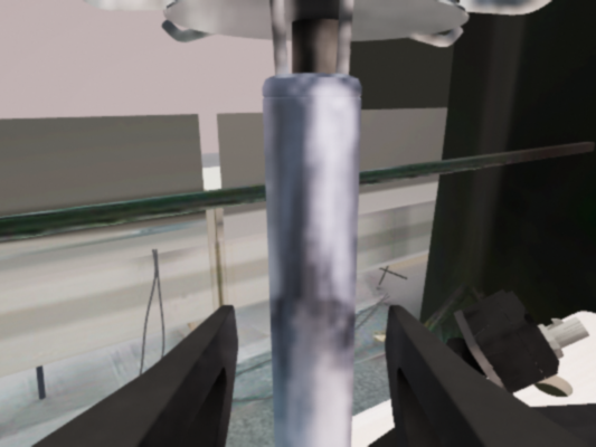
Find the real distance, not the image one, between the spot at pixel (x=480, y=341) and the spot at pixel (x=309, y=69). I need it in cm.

10.7

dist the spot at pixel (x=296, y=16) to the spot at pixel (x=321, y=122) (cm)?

5.8

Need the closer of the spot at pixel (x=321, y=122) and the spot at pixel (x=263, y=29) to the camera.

spot at pixel (x=321, y=122)

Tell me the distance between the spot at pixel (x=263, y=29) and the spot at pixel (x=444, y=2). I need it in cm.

6.7

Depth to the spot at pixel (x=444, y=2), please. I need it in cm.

9.7

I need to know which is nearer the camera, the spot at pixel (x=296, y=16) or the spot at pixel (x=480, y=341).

spot at pixel (x=296, y=16)

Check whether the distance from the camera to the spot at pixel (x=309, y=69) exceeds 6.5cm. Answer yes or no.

yes

